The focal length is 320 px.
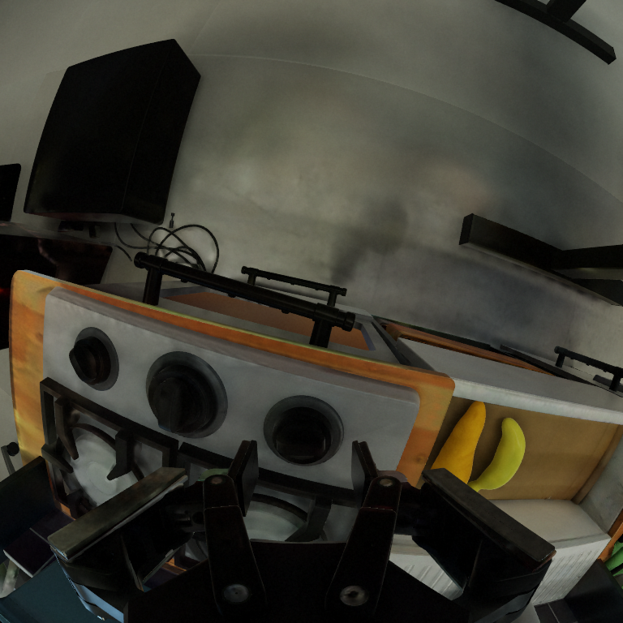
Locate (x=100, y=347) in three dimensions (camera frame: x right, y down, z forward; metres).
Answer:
(-0.146, 0.025, 0.187)

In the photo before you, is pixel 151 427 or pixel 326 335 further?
pixel 326 335

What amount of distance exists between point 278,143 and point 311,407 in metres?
0.738

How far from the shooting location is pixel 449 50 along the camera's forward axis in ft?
2.165

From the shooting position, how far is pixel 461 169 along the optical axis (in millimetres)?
702

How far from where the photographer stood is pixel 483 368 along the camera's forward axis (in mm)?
270

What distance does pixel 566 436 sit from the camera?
272mm

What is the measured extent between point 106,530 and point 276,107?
0.894 meters

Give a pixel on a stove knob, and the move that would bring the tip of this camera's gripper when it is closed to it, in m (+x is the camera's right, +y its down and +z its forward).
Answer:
(311, 430), offset (0.003, -0.005, 0.022)

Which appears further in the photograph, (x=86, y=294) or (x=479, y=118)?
(x=479, y=118)

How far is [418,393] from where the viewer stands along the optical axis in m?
0.193

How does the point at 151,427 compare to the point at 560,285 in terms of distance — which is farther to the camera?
the point at 560,285

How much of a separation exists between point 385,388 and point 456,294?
0.638 m

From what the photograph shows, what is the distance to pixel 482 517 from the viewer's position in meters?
0.071

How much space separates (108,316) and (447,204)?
0.762 m

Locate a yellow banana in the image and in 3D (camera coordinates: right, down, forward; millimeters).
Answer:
(512, 442), at (196, 128, 249)

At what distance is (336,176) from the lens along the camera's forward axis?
73.1cm

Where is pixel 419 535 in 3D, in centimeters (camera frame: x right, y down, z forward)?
(4.0, 8.3, 9.3)

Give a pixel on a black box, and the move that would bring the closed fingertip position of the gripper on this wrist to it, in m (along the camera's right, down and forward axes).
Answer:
(79, 152), offset (-0.582, -0.474, 0.430)

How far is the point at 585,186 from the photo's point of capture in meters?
0.666
